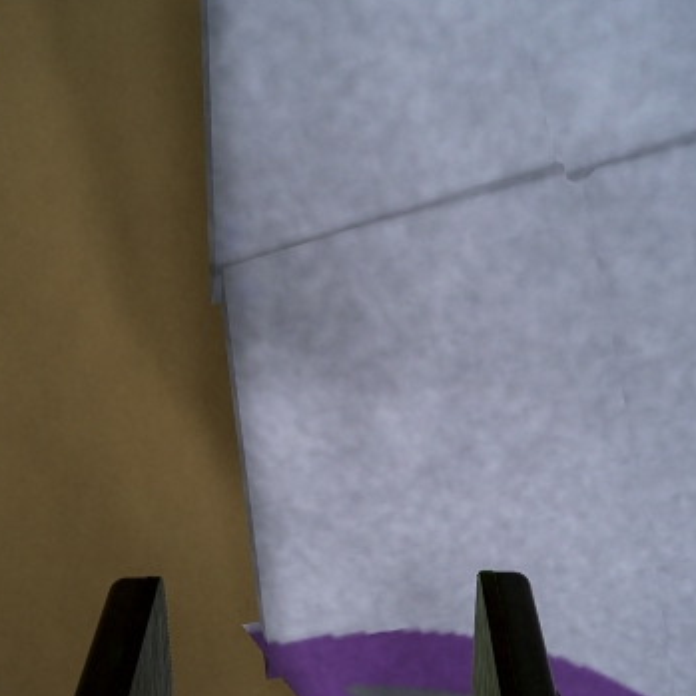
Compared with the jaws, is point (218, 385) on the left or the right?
left
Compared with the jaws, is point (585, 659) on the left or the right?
right
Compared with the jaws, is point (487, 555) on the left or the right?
right
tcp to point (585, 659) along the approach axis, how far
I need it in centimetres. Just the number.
4
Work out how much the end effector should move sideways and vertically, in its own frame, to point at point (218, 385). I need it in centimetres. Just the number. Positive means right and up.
-3, -2
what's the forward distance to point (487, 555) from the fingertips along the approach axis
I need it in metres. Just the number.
0.04
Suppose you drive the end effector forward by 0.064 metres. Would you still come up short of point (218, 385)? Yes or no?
Yes.
